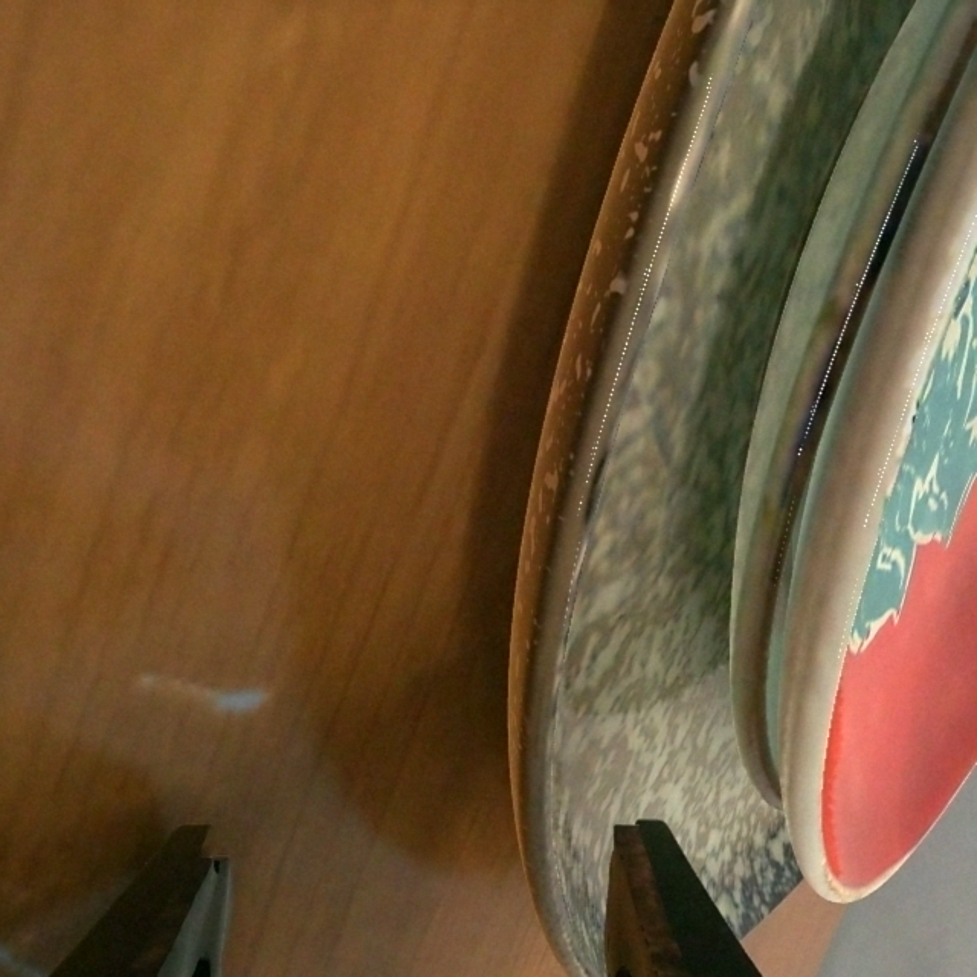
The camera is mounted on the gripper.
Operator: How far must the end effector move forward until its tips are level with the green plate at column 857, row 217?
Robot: Looking down the gripper's axis, the fingertips are behind the green plate at column 857, row 217 by 4.9cm.
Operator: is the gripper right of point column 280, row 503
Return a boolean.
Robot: true
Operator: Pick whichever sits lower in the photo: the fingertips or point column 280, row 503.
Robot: In the photo, the fingertips appear lower than point column 280, row 503.
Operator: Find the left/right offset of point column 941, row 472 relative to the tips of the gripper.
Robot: The left-right offset of point column 941, row 472 with respect to the end effector is 9.2cm right.
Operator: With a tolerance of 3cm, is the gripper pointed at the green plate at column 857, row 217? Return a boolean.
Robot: false
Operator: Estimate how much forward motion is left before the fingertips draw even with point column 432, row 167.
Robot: Counting only the direction the gripper points, point column 432, row 167 is ahead of the jaw tips by 3.6cm.
